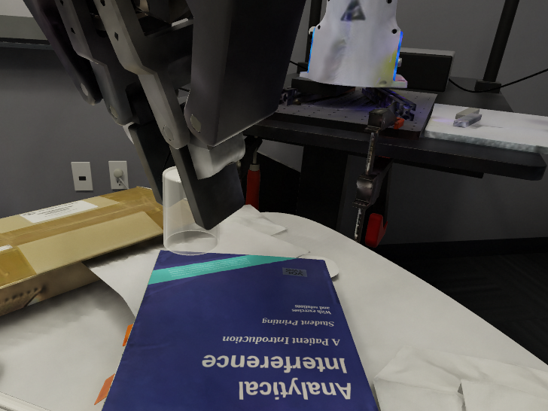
Depth to the brown cardboard box located at (59, 243), please.
[A] 18.8 cm
[B] 41.3 cm
[B]
For this image, determine the depth of the board located at (483, 129).
[A] 64.4 cm
[B] 30.4 cm
[C] 44.2 cm
[A]
Of pixel (47, 216) and pixel (16, 345), which has the smaller depth?
[A] pixel (16, 345)
[B] pixel (47, 216)
[A]
